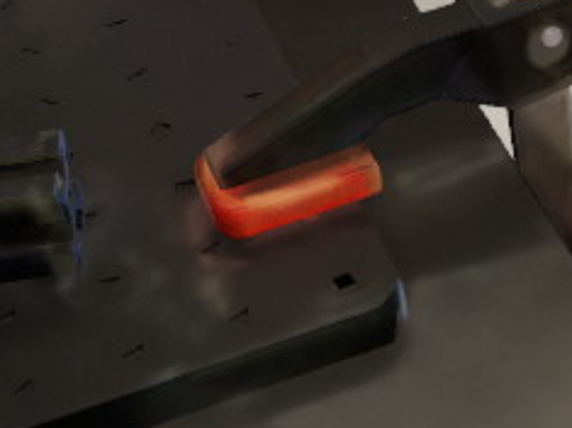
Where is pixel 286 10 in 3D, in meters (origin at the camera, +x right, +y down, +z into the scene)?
(0.000, -0.057, 0.586)

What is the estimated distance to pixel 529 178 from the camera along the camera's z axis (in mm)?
533

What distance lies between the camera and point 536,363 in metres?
0.469

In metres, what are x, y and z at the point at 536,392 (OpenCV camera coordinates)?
(0.056, 0.040, 0.462)

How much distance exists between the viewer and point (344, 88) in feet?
1.613

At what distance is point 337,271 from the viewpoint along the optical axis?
0.484 meters

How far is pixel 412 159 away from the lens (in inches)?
20.82

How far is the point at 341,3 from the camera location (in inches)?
23.01

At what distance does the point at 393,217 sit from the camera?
1.685ft

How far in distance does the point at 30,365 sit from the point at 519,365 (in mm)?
111

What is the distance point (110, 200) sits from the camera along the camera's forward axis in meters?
0.518

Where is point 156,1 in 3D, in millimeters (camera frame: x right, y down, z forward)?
(-36, -59, 579)

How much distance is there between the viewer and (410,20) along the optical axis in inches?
19.60
